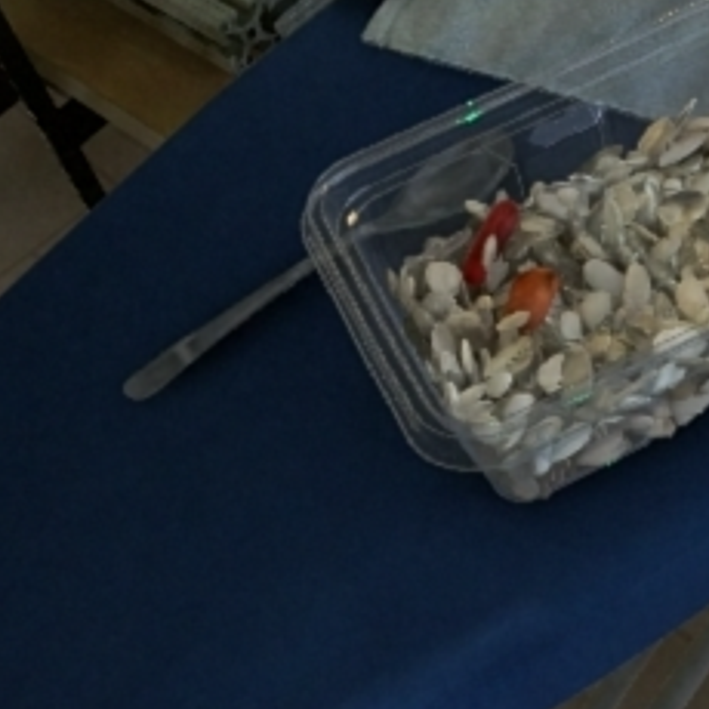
From the viewpoint of this shot, is the silver spoon seen at (183, 349) under 210 millimeters away? (yes/no)
=> no
Which of the spot at pixel (263, 374) or the spot at pixel (448, 362) is the shorter distance from the camera?
=> The spot at pixel (448, 362) is in front.
Say the depth of the spot at pixel (393, 661).
=> I'd estimate 392 millimeters.
Can you estimate how far the silver spoon seen at (183, 349) is from the pumpkin seeds seen at (633, 248)?
=> approx 174 millimeters
Tell me the distance from the viewpoint to the spot at pixel (383, 470).
=> Roughly 438 millimeters.
How much distance separates the camera from the pumpkin seeds seen at (633, 248)?
=> Depth: 422 millimeters.
What distance is the spot at pixel (476, 386) from the camera at?
=> Roughly 398 millimeters.
